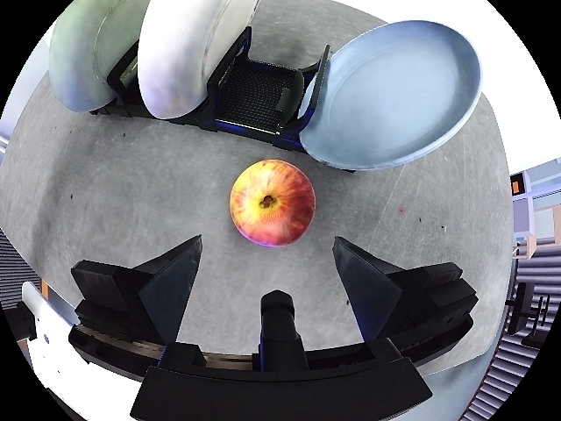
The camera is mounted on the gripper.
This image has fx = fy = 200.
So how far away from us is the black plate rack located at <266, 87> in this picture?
About 21.9 centimeters.
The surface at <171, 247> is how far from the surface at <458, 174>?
Looks like 44.1 centimeters.
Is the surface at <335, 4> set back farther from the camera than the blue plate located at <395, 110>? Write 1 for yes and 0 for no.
1
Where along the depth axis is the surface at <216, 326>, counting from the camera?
About 18.2 centimeters from the camera.
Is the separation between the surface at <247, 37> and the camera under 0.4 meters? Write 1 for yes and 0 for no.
1
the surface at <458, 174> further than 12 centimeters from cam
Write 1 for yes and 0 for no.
1
